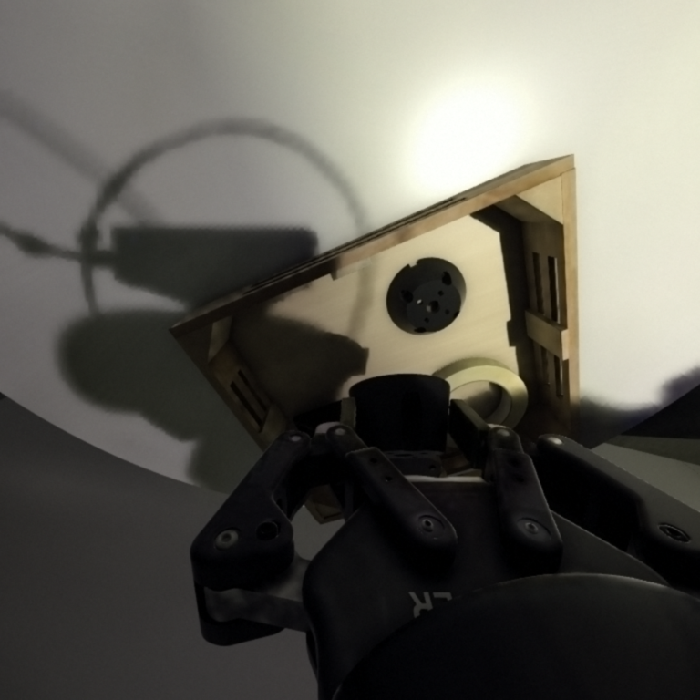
**What's the distance from my viewpoint to the cream tape roll at [508, 408]?**
~305 mm.

**From where this photo was taken, how far away is the surface at [497, 322]?**
~275 mm.

**depth check: the surface at [252, 194] vs the surface at [400, 697], which is farther**
The surface at [252, 194].

